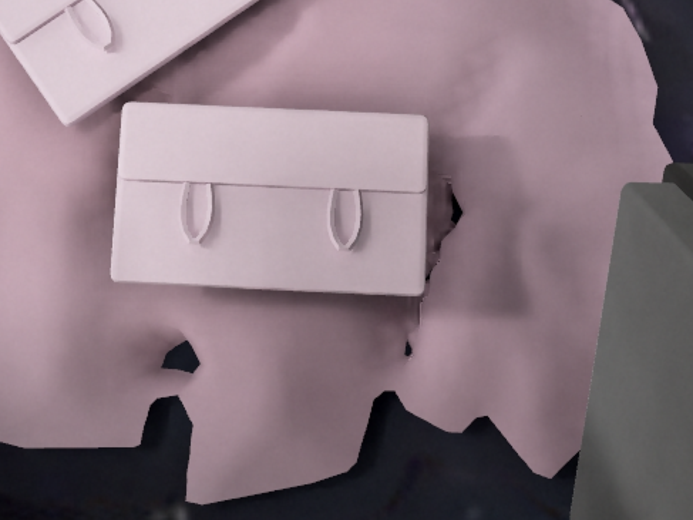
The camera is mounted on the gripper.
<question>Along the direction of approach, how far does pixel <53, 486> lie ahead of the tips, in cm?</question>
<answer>3.9 centimeters</answer>
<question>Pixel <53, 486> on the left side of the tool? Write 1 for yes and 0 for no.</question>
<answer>1</answer>
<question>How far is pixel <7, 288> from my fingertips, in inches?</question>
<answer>2.4 inches</answer>
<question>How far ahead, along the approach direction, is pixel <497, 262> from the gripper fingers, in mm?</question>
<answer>47 millimeters</answer>
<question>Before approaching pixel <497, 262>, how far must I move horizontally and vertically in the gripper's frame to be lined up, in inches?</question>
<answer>right by 0.9 inches, then down by 0.6 inches</answer>
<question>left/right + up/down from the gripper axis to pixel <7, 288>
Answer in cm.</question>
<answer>left by 3.4 centimeters, then down by 1.9 centimeters</answer>
